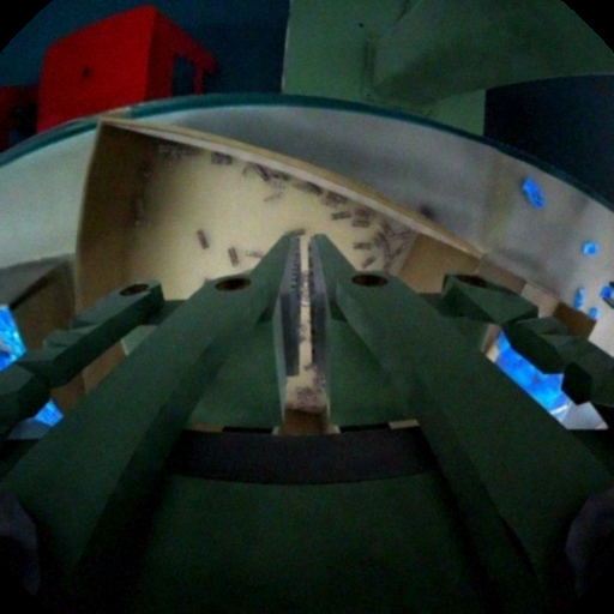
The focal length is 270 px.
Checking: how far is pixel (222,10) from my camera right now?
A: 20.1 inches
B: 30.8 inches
A

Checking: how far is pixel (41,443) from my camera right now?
0.5 inches

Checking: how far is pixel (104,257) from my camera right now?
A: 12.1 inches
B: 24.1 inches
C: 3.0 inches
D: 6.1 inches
D

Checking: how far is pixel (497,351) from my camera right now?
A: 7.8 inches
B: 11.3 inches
A

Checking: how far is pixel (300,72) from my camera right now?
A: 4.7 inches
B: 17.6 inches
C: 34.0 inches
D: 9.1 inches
B

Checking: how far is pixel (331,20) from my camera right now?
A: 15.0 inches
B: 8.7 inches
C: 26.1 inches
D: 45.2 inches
A

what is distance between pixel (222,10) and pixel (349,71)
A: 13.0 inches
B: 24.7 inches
B

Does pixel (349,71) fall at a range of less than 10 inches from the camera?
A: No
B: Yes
A

